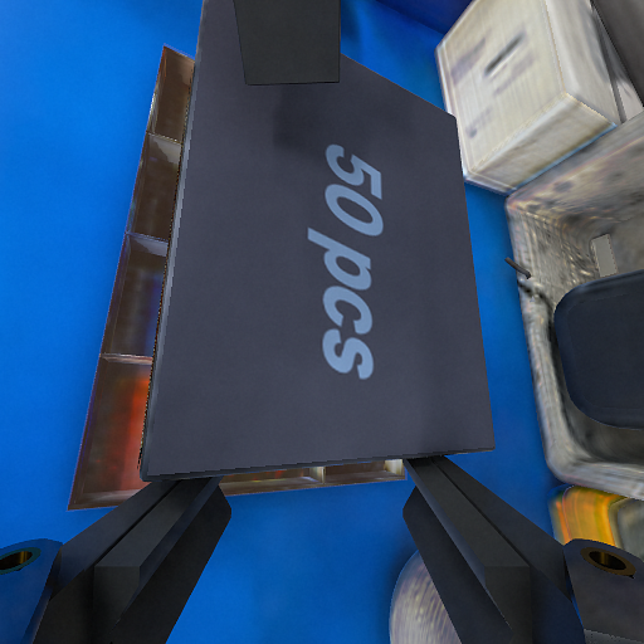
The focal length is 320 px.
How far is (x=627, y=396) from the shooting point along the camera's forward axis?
21.3cm

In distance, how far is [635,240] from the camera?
27.2cm

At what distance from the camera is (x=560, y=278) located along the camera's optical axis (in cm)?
28.6

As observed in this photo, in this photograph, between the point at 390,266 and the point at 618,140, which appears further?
the point at 618,140

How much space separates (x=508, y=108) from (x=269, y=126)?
23.0 centimetres

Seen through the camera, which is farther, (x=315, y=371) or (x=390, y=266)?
(x=390, y=266)

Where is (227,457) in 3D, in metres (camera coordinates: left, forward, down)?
(0.021, 0.070, 0.030)

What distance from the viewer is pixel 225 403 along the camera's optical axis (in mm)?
72

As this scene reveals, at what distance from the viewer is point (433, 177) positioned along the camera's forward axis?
12.5 cm

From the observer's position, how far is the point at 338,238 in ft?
0.319

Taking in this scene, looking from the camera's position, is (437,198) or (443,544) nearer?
(443,544)

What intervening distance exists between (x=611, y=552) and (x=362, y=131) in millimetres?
124

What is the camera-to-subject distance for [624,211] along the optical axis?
10.98 inches

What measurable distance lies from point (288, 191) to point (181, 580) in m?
0.100

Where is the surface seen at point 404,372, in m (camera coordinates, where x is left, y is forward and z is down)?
(-0.025, 0.097, 0.015)

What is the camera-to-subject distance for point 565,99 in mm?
206

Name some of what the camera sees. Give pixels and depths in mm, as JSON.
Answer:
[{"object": "dark box", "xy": [312, 366], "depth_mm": 84}]

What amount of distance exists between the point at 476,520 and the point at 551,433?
9.15 inches
